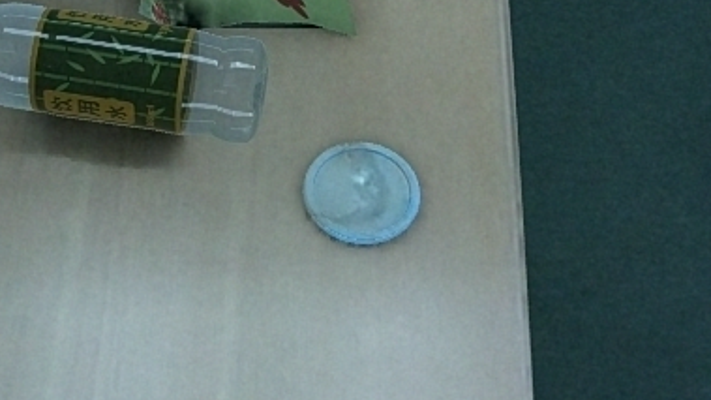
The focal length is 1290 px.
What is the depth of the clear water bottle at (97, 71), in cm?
77.4
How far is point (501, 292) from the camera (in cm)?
77.5
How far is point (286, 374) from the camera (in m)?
0.726
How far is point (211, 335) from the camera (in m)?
0.731
